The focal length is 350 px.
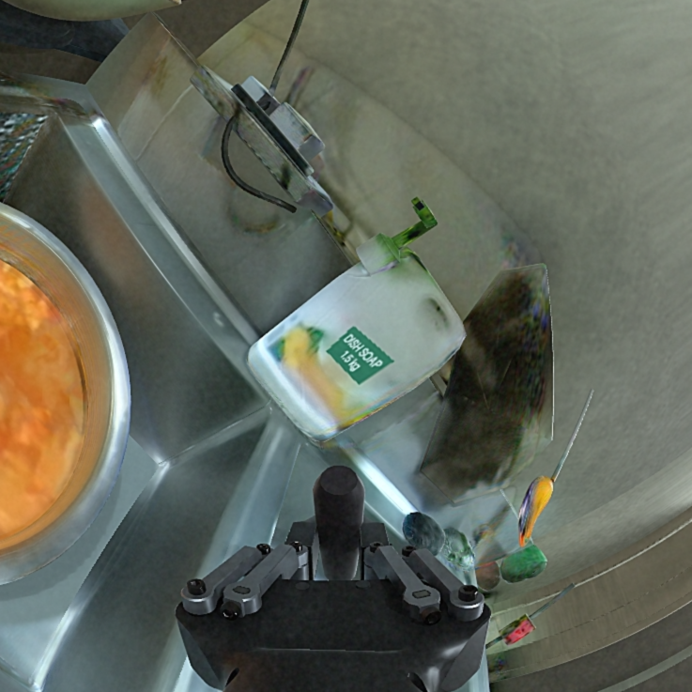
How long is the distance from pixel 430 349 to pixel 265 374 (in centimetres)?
18.9

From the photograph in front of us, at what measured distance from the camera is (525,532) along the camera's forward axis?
0.374 metres

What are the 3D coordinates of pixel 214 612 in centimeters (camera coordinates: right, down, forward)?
(-3.9, 7.8, 7.5)

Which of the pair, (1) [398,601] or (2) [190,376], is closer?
(1) [398,601]

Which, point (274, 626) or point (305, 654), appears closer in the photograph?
point (305, 654)

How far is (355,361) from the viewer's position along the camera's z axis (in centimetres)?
37.1

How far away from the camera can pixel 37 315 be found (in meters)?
0.303

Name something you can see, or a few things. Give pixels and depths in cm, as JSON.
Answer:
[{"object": "white detergent bottle", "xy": [405, 323], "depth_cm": 35.5}, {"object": "orange teardrop", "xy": [534, 505], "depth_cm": 35.1}, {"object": "power strip", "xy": [290, 174], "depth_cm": 33.4}, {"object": "black cord", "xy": [224, 153], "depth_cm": 31.1}]

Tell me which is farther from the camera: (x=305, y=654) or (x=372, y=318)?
(x=372, y=318)

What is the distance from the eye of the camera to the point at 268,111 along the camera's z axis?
0.335 m

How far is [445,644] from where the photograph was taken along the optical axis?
0.062 meters

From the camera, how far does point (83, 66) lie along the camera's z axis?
0.317 meters

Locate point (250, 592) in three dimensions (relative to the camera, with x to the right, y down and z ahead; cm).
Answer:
(-2.8, 7.1, 8.0)

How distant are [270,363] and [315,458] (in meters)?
0.139

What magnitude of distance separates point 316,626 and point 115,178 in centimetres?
47.7

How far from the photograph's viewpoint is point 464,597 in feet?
0.241

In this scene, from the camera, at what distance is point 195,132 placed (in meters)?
0.352

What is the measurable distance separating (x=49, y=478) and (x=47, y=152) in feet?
1.304
